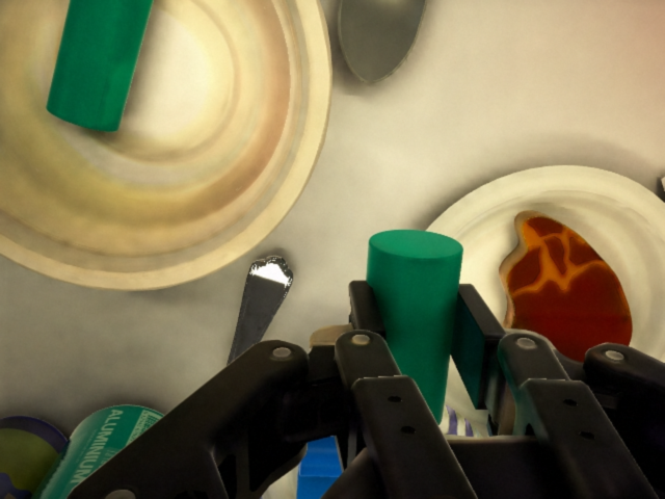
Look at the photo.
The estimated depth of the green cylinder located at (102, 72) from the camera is 21.0 centimetres.
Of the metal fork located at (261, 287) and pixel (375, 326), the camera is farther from the metal fork located at (261, 287).
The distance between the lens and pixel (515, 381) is 11.4 centimetres.
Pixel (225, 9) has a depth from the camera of 22.6 centimetres.
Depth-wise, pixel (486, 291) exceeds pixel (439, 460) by 19.4 centimetres.
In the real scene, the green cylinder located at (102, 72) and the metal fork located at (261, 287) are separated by 11.9 centimetres, point to point.
